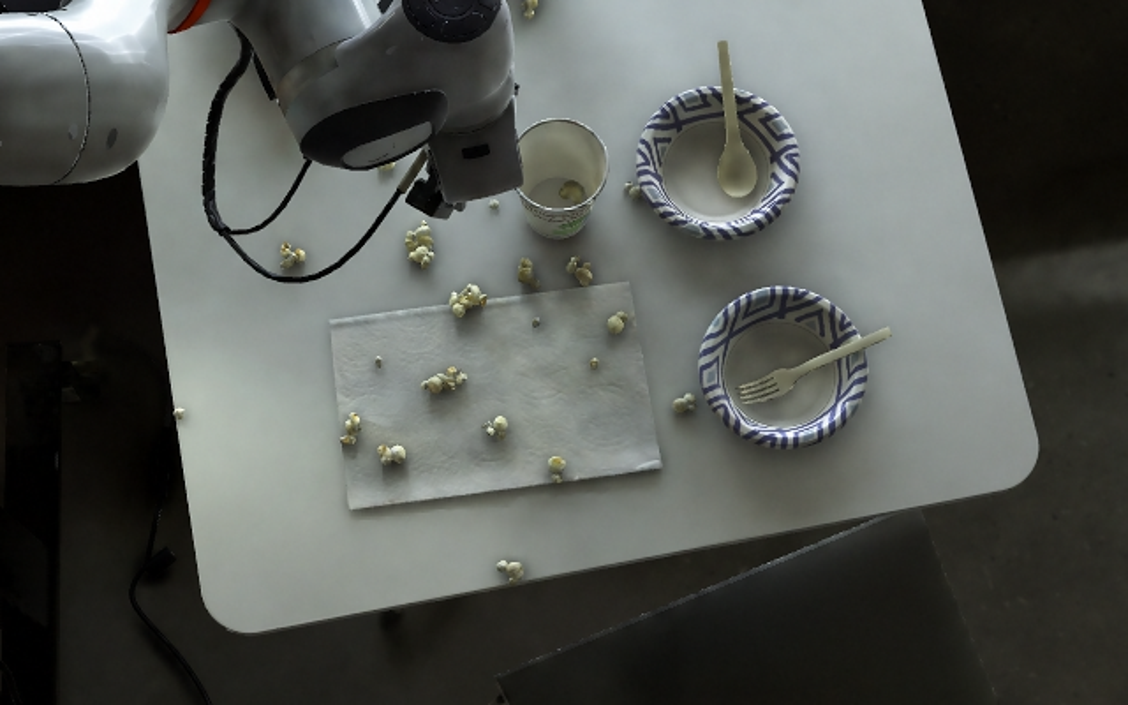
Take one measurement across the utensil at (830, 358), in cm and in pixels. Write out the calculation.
Actual span ≈ 14.8 cm
Opposite edges: (741, 400), (891, 331)
Apparent span = √((891 − 741)² + (400 − 331)²) = 165 px
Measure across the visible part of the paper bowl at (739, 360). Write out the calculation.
Actual span ≈ 15.1 cm
Opposite edges: (697, 368), (866, 368)
Apparent span = 866 − 697 = 169 px
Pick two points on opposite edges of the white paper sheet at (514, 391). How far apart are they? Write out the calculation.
Actual span ≈ 28.0 cm
Opposite edges: (338, 415), (644, 374)
Apparent span = √((644 − 338)² + (415 − 374)²) = 309 px
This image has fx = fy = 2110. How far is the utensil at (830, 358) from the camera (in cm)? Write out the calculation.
Distance = focal length × actual span / apparent span = 2110 × 14.8 / 165 = 189.3 cm
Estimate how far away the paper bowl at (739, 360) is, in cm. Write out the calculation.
Distance = focal length × actual span / apparent span = 2110 × 15.1 / 169 = 188.5 cm
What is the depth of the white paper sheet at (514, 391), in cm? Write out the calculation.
Distance = focal length × actual span / apparent span = 2110 × 28.0 / 309 = 191.2 cm
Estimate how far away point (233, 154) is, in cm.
198.0
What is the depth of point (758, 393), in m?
1.915
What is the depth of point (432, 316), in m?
1.937
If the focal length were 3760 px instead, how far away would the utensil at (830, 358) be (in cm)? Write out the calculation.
Distance = focal length × actual span / apparent span = 3760 × 14.8 / 165 = 337.3 cm
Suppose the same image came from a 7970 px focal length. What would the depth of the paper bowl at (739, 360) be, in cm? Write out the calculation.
Distance = focal length × actual span / apparent span = 7970 × 15.1 / 169 = 712.1 cm
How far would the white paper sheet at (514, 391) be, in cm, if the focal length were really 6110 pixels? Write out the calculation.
Distance = focal length × actual span / apparent span = 6110 × 28.0 / 309 = 553.7 cm
